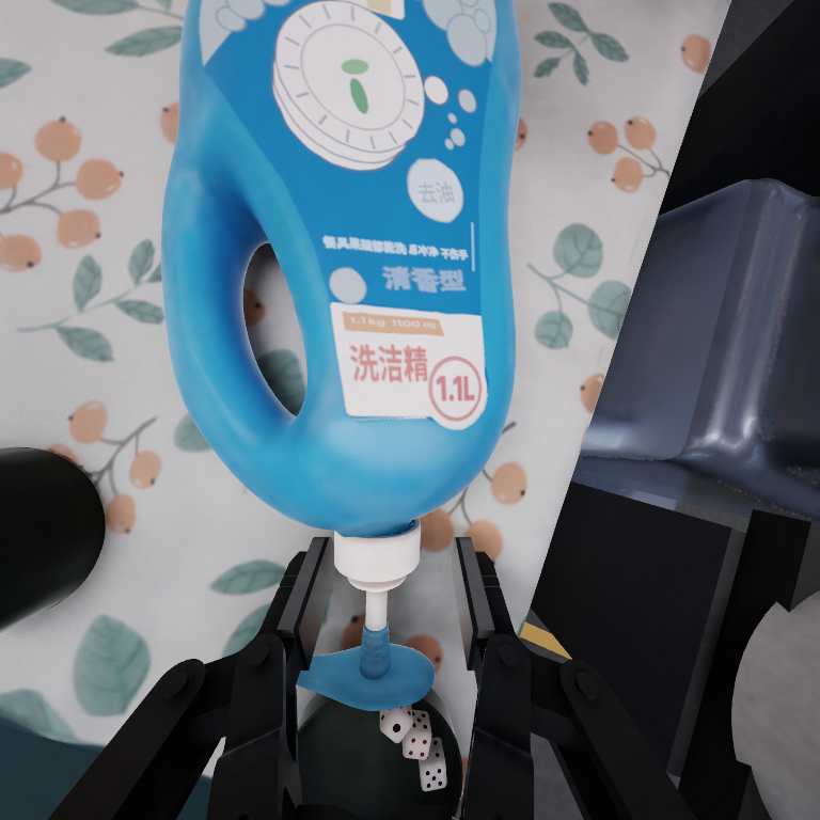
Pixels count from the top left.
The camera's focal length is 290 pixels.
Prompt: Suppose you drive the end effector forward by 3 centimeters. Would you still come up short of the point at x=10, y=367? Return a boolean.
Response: True

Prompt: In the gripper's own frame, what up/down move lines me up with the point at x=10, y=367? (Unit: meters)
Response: 0.068 meters up

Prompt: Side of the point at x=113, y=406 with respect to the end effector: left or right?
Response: Left

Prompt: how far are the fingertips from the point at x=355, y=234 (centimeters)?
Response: Approximately 12.1 centimeters

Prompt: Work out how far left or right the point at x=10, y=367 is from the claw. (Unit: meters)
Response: 0.186 meters left

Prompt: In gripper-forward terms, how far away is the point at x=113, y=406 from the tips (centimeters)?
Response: Approximately 4.4 centimeters

